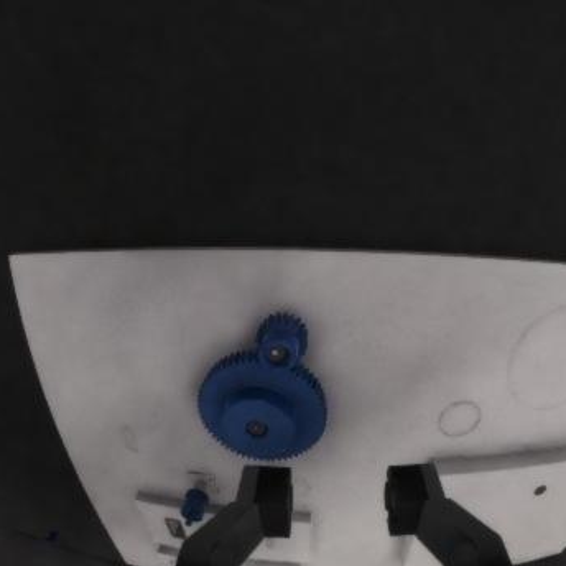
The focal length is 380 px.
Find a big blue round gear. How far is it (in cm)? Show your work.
Position in the image: (300, 425)
Endpoints: (199, 388), (325, 425)
Apparent size = sqrt((325 - 199)^2 + (425 - 388)^2) = 131 px
Physical size ≈ 6.2 cm
Distance = focal length * physical size / apparent size = 380 * 6.2 / 131 = 18.0 cm
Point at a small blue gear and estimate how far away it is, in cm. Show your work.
Position in the image: (278, 333)
Endpoints: (255, 341), (307, 341)
Apparent size = 307 - 255 = 52 px
Physical size ≈ 2.2 cm
Distance = focal length * physical size / apparent size = 380 * 2.2 / 52 = 16.1 cm
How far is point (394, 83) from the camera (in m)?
0.135
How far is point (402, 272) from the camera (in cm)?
15.7
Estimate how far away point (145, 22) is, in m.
0.125
